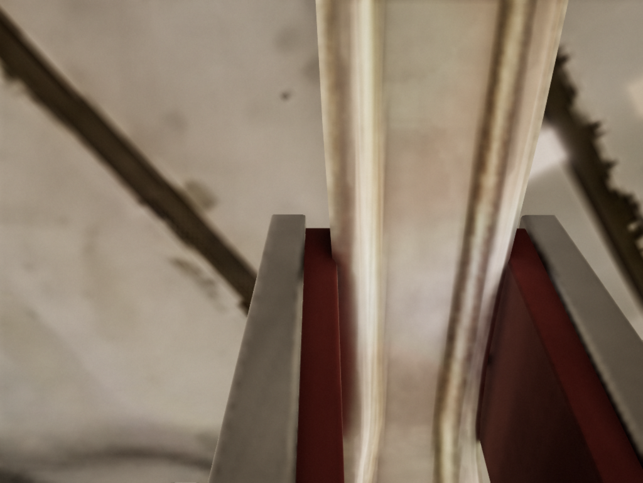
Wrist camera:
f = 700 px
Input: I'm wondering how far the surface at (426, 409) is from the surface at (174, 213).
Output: Approximately 15 cm.
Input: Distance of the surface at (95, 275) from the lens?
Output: It's 22 cm away.
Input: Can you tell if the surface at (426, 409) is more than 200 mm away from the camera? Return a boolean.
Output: False
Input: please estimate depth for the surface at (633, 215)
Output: Roughly 21 cm from the viewpoint.
